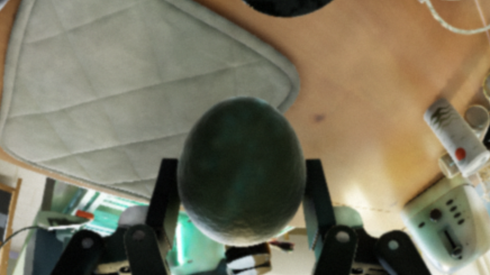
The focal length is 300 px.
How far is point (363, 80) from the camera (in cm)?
25.9
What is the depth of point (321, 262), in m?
0.086
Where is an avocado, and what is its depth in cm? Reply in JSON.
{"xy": [218, 186], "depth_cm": 10.4}
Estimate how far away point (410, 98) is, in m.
0.295
